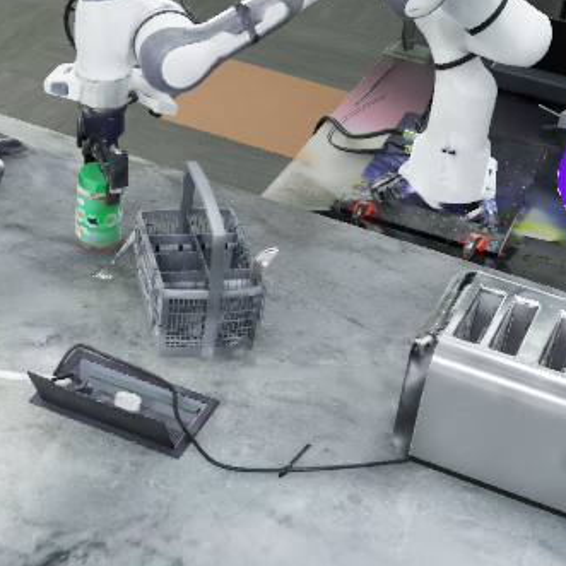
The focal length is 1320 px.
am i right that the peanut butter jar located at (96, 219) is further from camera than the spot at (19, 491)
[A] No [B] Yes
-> [B]
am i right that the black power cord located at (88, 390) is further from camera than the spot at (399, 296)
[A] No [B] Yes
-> [A]
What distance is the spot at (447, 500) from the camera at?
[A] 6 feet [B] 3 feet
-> [A]
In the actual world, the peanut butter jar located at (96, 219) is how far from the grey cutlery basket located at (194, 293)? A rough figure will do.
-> 1 foot
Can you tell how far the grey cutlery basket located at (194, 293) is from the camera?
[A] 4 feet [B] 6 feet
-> [B]
